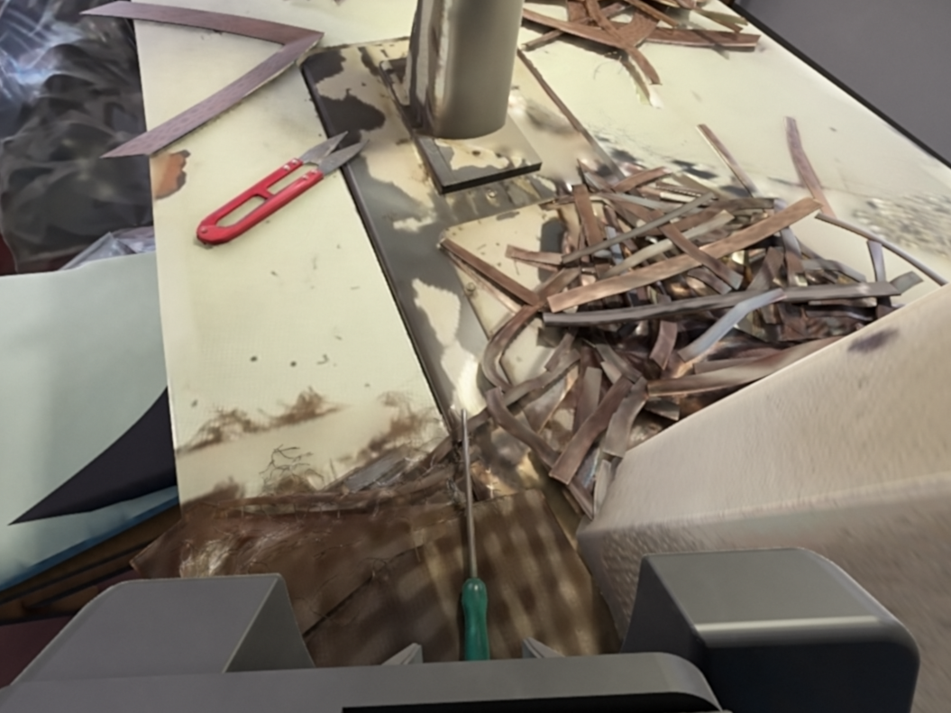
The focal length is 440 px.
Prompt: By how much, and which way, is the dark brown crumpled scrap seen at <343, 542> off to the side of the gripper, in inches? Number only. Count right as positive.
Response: -1.9

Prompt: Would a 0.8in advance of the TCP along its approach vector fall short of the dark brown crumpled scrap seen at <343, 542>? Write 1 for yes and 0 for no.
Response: 1

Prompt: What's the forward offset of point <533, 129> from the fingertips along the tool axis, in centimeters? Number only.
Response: 24.7

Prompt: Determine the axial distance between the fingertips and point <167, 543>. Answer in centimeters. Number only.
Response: 4.5

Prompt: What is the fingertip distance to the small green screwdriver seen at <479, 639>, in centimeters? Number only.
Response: 2.1

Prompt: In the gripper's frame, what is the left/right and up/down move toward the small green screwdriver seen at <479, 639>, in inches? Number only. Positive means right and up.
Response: 0.1, -0.5

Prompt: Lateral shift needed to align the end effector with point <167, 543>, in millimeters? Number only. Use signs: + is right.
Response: -121

